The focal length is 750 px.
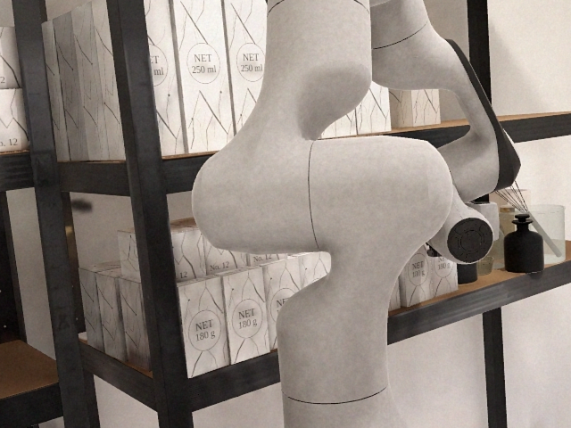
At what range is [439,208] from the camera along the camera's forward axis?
0.685m

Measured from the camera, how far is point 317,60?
724 millimetres

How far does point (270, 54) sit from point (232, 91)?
458 millimetres

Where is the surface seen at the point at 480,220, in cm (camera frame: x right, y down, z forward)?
(28.4, 1.0, 108.8)

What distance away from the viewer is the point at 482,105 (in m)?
1.075

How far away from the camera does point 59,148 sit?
1.363 meters

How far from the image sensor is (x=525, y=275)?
63.24 inches

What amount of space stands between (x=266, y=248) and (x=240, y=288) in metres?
0.468

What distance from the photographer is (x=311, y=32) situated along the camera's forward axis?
733mm

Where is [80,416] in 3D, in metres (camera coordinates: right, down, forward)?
(-0.303, 0.301, 1.121)

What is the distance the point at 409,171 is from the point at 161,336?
564mm

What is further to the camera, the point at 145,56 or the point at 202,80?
the point at 202,80

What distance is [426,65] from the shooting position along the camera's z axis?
3.312 ft

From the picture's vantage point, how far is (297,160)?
0.702m

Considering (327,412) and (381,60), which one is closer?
(327,412)

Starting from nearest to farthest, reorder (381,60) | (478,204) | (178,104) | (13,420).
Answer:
(381,60), (13,420), (178,104), (478,204)

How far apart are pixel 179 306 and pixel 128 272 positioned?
0.145m
